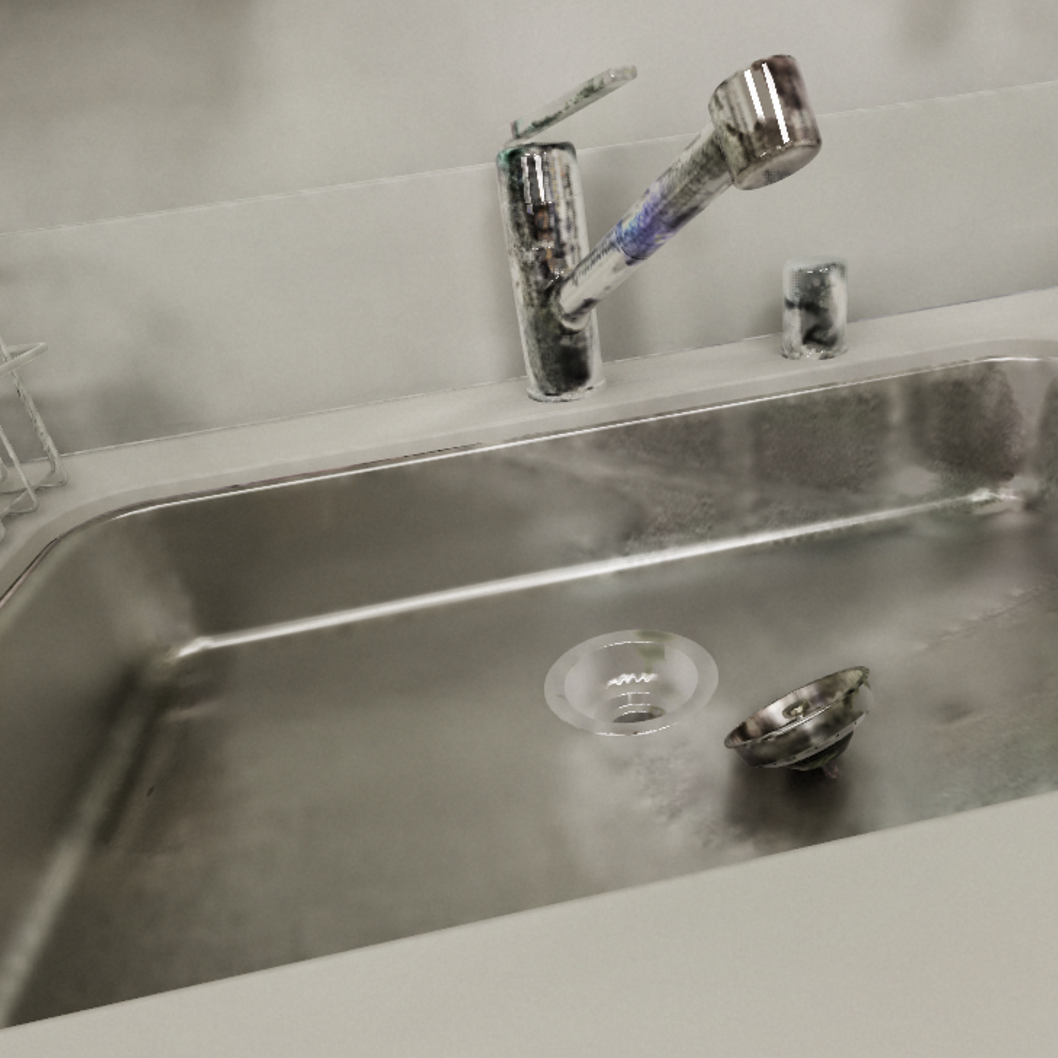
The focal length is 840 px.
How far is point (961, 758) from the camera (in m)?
0.451
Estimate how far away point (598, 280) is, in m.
0.523
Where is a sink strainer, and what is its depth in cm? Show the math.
Pixel: (820, 730)
Edge pixels: (749, 766), (871, 705)
Apparent span = √((871 - 749)² + (766 - 705)²) = 136 px
True span ≈ 7.0 cm
Depth = focal length × true span / apparent span = 840 × 7.0 / 136 = 43.2 cm
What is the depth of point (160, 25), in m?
0.543
